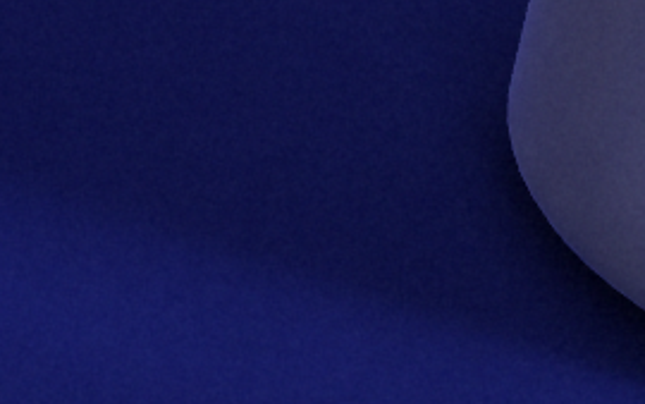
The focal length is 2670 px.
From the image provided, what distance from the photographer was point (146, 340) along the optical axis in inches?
10.61

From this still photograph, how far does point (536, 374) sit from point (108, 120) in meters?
0.060

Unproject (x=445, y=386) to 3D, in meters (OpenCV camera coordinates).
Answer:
(0.013, 0.019, 0.272)

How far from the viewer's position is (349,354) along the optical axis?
0.898 feet

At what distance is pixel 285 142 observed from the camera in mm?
307

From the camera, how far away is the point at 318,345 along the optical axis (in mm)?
274

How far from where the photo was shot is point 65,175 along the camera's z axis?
293 millimetres

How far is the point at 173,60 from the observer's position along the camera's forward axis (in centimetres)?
31.8

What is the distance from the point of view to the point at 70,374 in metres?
0.263

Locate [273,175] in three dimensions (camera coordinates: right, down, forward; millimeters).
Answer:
(-5, -3, 301)

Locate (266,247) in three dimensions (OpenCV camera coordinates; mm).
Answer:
(-6, 5, 288)

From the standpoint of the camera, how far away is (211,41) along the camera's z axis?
0.324m

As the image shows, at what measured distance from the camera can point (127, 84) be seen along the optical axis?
312 mm
